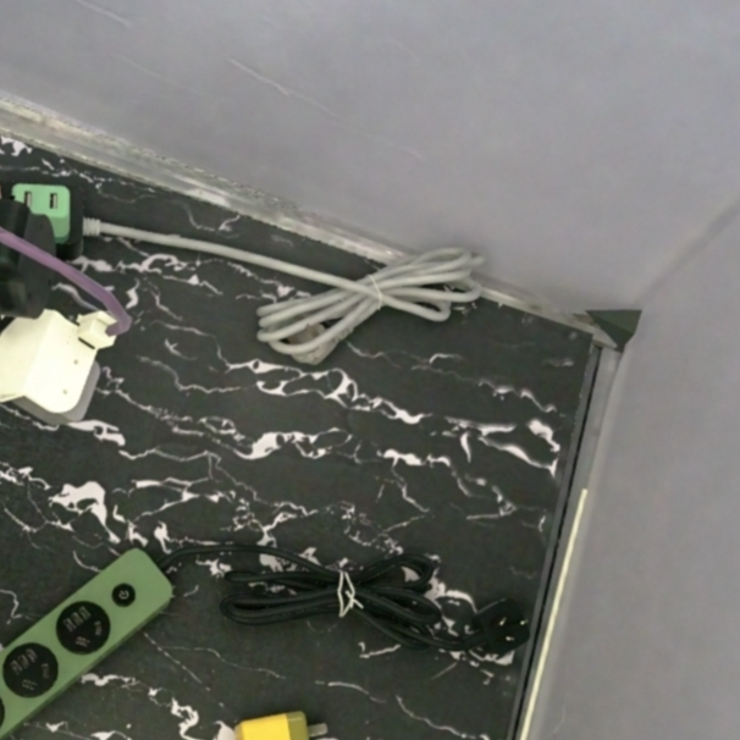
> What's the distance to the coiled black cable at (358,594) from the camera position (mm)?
1092 mm
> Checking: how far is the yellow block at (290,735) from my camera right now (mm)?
1045 mm
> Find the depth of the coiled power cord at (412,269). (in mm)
1187 mm
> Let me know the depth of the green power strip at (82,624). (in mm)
1049 mm
